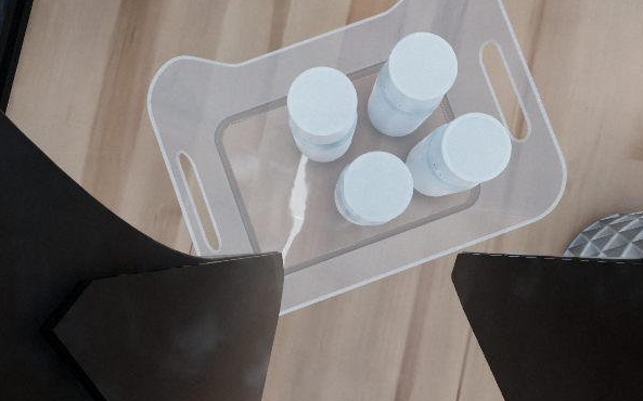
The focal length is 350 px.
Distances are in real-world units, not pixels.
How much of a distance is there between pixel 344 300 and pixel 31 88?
11.13 inches

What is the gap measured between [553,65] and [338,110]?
191 mm

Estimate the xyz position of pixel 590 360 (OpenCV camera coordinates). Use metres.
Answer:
(0.046, 0.027, 0.058)

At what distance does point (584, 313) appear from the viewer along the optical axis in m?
0.06

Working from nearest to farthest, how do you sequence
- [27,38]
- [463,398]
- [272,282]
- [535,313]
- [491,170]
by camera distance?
[535,313]
[272,282]
[491,170]
[463,398]
[27,38]

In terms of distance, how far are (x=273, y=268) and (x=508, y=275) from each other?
0.06m

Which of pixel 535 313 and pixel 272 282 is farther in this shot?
pixel 272 282

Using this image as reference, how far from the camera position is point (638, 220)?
0.22m

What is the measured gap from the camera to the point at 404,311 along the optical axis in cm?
25.2

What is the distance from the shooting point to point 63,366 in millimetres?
25

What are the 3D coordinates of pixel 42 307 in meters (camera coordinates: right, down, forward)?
(-0.019, 0.007, 0.024)

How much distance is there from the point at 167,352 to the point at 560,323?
68mm

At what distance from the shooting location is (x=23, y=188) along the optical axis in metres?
0.02

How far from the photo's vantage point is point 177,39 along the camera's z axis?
0.877 ft

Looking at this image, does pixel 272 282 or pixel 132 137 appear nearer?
pixel 272 282

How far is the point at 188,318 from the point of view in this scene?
0.04 metres

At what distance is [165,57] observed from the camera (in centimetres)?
26.7
